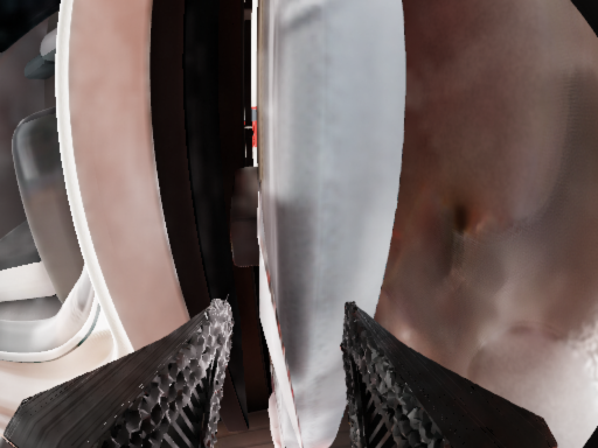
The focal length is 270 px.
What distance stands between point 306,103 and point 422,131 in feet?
1.94

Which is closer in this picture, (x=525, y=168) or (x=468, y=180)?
(x=525, y=168)

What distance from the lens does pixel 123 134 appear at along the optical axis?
5.25 inches

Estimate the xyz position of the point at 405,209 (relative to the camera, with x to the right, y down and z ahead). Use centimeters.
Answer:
(28.1, -3.8, 67.9)

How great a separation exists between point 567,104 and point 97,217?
512 mm

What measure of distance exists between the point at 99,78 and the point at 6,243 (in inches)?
36.22

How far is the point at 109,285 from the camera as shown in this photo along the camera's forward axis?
0.15 meters

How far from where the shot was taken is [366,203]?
0.10m

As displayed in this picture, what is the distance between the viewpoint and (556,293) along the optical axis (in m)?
0.26

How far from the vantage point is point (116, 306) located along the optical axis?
0.519 ft

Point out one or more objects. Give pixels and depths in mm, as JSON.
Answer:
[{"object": "thin flat rectangular sheet", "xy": [268, 275], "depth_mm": 51}]

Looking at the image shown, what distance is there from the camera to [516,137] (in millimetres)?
316

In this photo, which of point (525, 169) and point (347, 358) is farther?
point (525, 169)

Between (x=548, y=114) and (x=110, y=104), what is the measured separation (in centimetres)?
48.6

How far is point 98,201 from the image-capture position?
133 millimetres

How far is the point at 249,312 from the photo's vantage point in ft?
1.81

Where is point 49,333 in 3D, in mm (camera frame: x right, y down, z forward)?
(-361, 158, 255)

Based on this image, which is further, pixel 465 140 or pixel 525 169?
pixel 465 140
